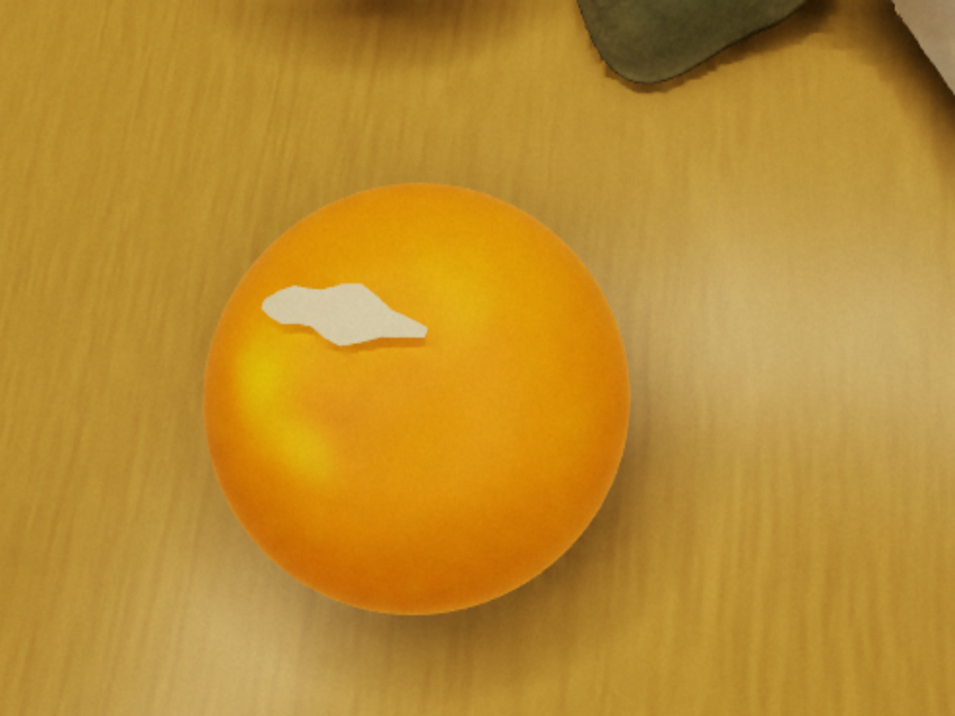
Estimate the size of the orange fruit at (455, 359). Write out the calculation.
Real size ≈ 6.8 cm
Edge pixels: (264, 551), (568, 247)
Size in pixels = √((568 - 264)² + (551 - 247)²) = 430 px
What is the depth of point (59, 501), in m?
0.20
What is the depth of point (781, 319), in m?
0.19
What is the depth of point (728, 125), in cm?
20.4
